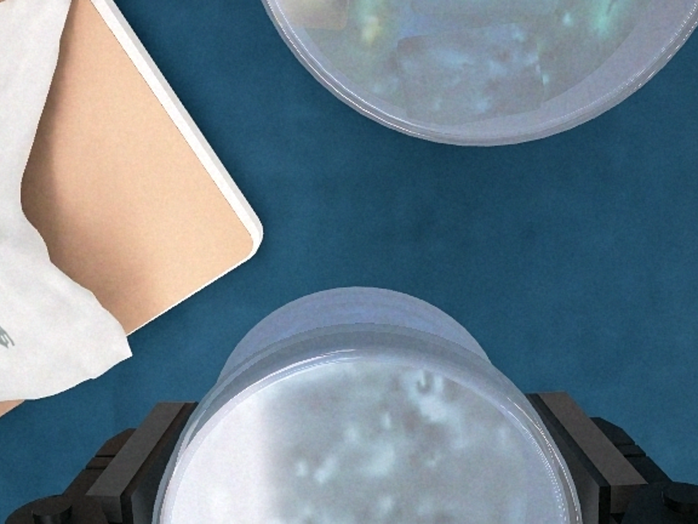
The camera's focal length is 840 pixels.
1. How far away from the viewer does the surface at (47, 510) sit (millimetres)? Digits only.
106
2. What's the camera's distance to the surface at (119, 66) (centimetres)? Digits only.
23.0
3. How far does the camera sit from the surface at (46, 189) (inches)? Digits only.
9.3
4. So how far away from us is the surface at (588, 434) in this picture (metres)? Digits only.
0.129
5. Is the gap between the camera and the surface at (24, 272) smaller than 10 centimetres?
no
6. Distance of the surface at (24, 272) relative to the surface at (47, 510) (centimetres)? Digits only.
11.8
